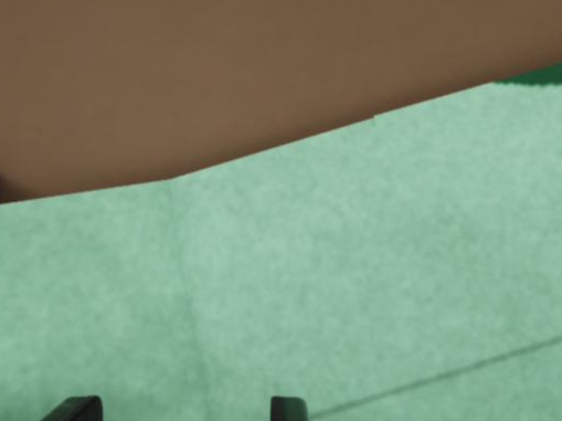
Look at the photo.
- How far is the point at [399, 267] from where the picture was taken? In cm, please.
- 16.5 cm
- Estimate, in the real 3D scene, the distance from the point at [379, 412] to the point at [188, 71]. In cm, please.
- 12.4 cm
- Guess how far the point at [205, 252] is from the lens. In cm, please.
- 16.6 cm
